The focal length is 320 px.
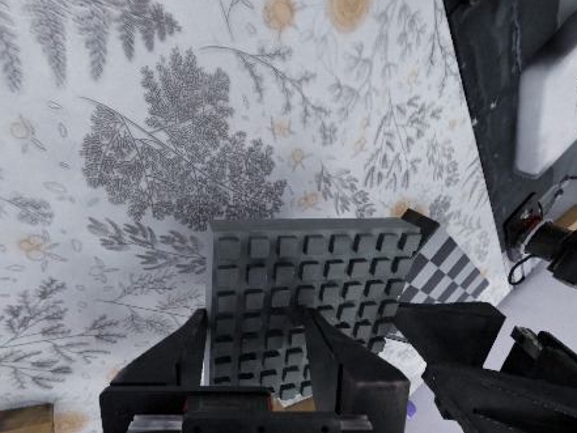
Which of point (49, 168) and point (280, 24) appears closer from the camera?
point (49, 168)

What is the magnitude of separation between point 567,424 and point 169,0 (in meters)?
0.297

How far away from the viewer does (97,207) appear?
0.617 ft

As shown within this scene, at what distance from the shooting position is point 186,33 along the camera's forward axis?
0.612 ft

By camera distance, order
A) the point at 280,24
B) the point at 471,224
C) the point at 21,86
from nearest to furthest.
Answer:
the point at 21,86 < the point at 280,24 < the point at 471,224

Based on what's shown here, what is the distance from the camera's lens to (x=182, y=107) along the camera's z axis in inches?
7.84

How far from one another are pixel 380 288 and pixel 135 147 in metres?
0.175

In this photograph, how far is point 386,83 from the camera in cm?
29.3

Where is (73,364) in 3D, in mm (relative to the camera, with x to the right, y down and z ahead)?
(-174, 120, 217)

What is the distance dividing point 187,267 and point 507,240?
0.627 meters

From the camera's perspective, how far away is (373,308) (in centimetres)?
20.8

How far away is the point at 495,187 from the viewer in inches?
20.28

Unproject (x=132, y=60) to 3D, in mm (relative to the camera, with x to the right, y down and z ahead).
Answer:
(-86, -80, 175)

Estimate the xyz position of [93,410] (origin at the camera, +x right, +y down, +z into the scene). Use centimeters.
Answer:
(-18.2, 18.1, 24.5)

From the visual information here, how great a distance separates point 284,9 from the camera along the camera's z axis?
21.6cm

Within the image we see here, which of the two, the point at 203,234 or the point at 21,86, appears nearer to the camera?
the point at 21,86

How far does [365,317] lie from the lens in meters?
0.208

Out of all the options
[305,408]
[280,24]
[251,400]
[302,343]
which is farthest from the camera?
[305,408]

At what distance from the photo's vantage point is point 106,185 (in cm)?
18.7

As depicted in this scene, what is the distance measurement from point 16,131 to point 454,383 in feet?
0.852

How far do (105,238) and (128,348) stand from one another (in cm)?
11.0

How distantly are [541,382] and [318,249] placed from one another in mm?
127

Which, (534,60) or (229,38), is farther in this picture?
(534,60)
